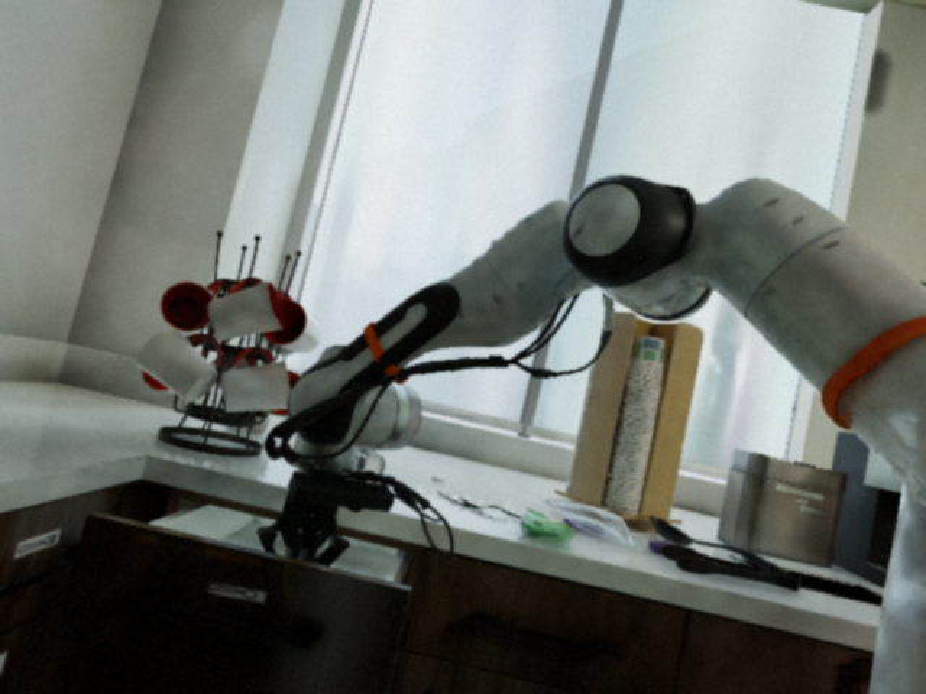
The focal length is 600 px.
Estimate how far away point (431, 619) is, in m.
0.922
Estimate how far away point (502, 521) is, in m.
1.062
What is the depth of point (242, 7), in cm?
166.6
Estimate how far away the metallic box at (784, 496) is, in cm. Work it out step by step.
Real span ≈ 21.8 cm
Edges: (772, 556), (792, 461)
Span in the image = √((792 − 772)² + (556 − 461)²) = 97 px
Depth = focal length × real span ÷ span in the image = 600 × 21.8 ÷ 97 = 134.8 cm
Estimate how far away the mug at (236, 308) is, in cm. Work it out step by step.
Real span ≈ 13.3 cm
Edges: (208, 314), (280, 300)
Span in the image = √((280 − 208)² + (314 − 300)²) = 73 px
Depth = focal length × real span ÷ span in the image = 600 × 13.3 ÷ 73 = 109.3 cm
